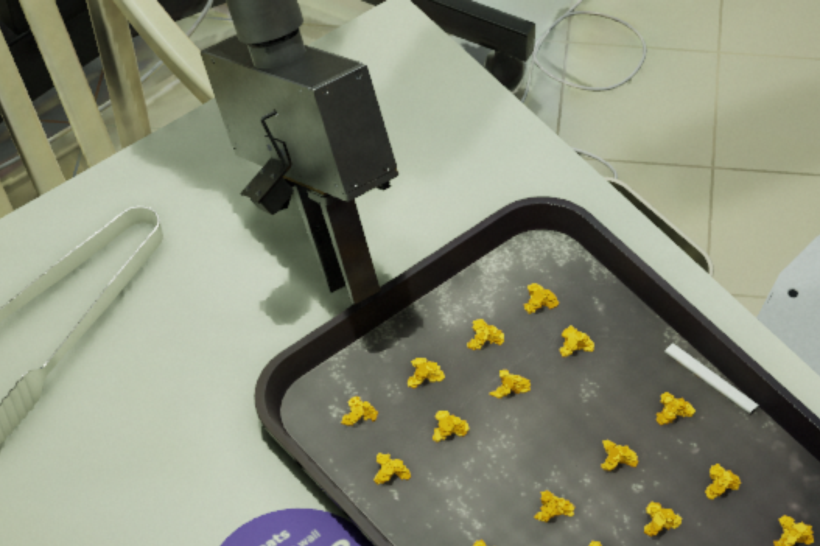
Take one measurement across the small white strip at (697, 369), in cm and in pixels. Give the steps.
Physical size ≈ 8.2 cm
Edge pixels: (667, 347), (754, 410)
Size in the image = √((754 - 667)² + (410 - 347)²) = 107 px
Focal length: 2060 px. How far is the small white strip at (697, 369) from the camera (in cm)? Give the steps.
Distance from the camera = focal length × physical size / size in the image = 2060 × 8.2 / 107 = 157.9 cm
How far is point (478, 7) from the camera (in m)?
2.58
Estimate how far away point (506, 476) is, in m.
1.46
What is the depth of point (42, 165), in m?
2.01
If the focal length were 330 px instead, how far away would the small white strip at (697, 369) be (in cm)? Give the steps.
Distance from the camera = focal length × physical size / size in the image = 330 × 8.2 / 107 = 25.3 cm
